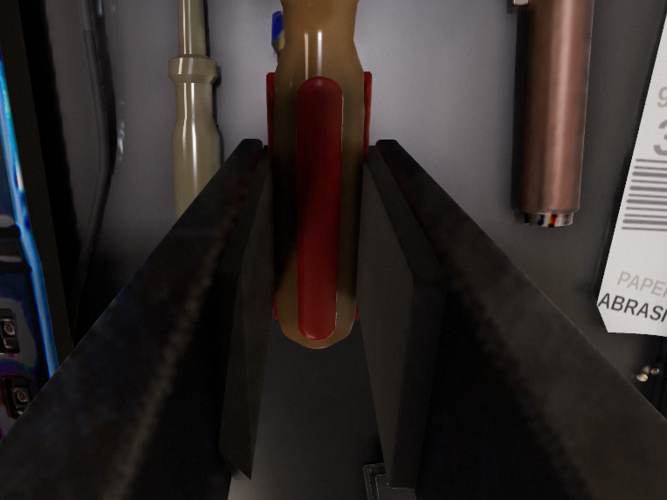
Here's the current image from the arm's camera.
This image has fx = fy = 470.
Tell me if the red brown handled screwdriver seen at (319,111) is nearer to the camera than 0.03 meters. no
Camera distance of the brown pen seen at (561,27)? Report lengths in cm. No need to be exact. ~12 centimeters
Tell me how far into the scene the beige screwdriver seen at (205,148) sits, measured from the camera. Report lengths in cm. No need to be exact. ~13 centimeters
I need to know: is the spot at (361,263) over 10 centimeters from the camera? no
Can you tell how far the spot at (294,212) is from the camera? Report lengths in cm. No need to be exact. ~8 centimeters
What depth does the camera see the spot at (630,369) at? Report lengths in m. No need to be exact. ~0.16 meters
